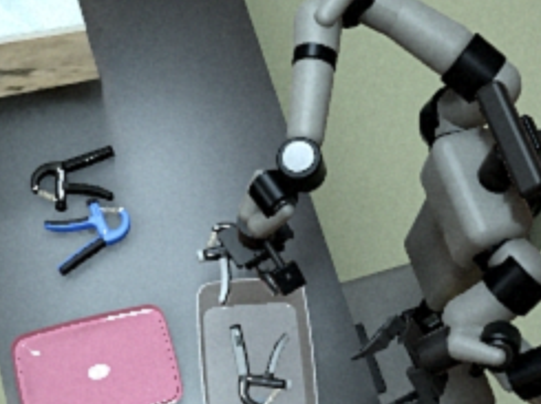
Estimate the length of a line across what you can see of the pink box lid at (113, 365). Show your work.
Physical size ≈ 26.6 cm
Endpoints: (17, 390), (174, 351)
Apparent size = sqrt((174 - 17)^2 + (390 - 351)^2) = 162 px
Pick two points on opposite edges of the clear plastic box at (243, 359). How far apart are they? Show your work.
Physical size ≈ 19.7 cm
Endpoints: (198, 363), (313, 353)
Apparent size = sqrt((313 - 198)^2 + (363 - 353)^2) = 115 px
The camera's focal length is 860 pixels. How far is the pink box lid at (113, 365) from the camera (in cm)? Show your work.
Distance = focal length * physical size / apparent size = 860 * 26.6 / 162 = 141.2 cm
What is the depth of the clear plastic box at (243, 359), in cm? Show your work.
Distance = focal length * physical size / apparent size = 860 * 19.7 / 115 = 147.3 cm
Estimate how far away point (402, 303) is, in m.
2.35
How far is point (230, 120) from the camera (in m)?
1.65
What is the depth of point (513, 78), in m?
1.28
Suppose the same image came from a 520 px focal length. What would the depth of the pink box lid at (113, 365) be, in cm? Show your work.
Distance = focal length * physical size / apparent size = 520 * 26.6 / 162 = 85.4 cm
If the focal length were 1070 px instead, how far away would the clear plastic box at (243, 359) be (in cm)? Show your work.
Distance = focal length * physical size / apparent size = 1070 * 19.7 / 115 = 183.3 cm
